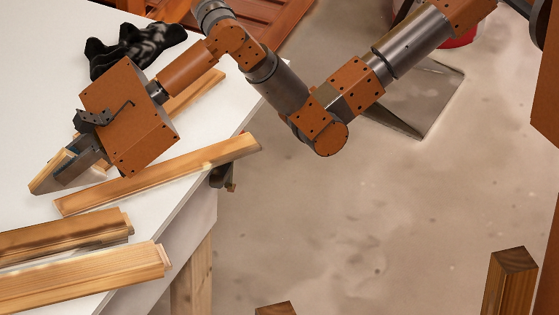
Can you tell how much farther the camera is from the point at (x=345, y=231) than from the brown wooden post near (x=504, y=278), in m? Leave out the unit.
1.52
Say which is nearer to the lens: the short brown wooden rail near (x=47, y=243) or the point at (x=549, y=292).
short brown wooden rail near (x=47, y=243)
i need the depth for the light wooden block near (x=43, y=183)
Measure in m. Leave out the unit.
1.94
Let me know the depth of the wooden slat near (x=105, y=190). Measure in m. Leave out the unit.
2.02
